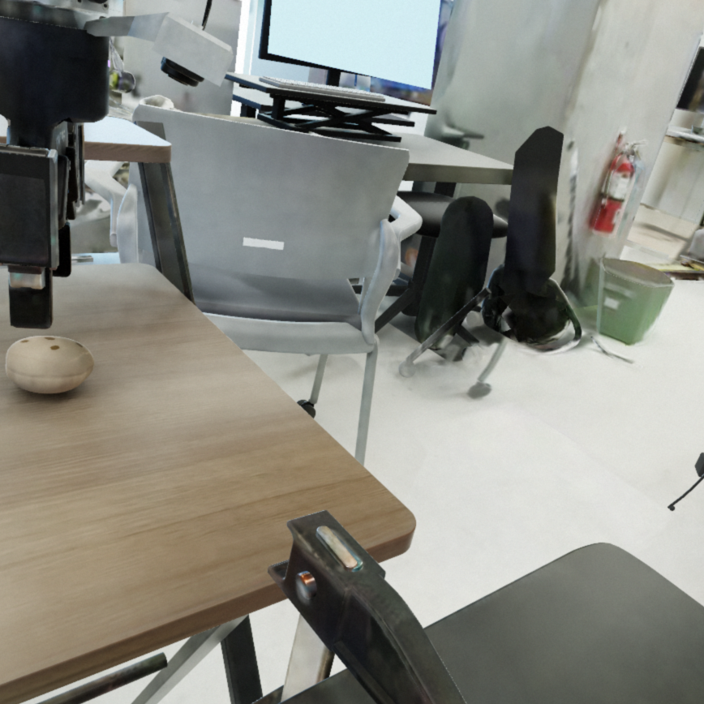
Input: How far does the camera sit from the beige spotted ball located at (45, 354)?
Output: 1.4 feet
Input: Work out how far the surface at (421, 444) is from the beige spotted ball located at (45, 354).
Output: 4.9 feet
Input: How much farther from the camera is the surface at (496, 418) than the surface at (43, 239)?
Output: 5.7 feet
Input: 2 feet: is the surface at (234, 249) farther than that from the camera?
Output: yes
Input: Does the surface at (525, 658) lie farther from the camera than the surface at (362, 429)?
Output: no
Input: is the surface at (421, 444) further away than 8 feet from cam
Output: no
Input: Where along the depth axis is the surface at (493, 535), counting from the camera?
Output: 5.1 feet
